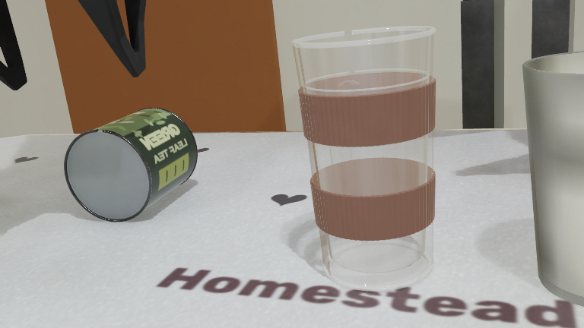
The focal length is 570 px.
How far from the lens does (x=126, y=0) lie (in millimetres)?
378

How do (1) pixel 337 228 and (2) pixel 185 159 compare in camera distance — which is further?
(2) pixel 185 159

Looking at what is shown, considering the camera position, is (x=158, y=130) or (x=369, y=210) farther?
(x=158, y=130)

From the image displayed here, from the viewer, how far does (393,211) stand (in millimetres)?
281

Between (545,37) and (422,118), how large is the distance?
580 mm

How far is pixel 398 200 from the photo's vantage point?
27.9 cm

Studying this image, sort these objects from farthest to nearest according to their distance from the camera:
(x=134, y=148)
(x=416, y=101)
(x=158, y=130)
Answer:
(x=158, y=130) → (x=134, y=148) → (x=416, y=101)

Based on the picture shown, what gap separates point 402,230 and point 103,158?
0.240 m

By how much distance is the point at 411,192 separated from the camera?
282 mm

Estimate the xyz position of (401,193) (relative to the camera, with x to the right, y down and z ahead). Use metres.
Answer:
(0.053, 0.014, 0.279)

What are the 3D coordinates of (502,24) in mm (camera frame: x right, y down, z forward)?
(308, -205, 840)

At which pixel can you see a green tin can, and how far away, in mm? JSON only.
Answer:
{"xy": [141, 175], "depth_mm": 417}

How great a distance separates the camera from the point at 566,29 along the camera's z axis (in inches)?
29.47

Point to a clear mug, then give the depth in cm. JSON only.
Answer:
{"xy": [356, 83], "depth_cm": 26.2}

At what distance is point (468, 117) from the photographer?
846 millimetres

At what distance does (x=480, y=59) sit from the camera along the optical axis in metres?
0.813

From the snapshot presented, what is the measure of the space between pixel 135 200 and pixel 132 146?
0.043 m

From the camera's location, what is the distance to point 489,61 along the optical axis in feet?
2.651
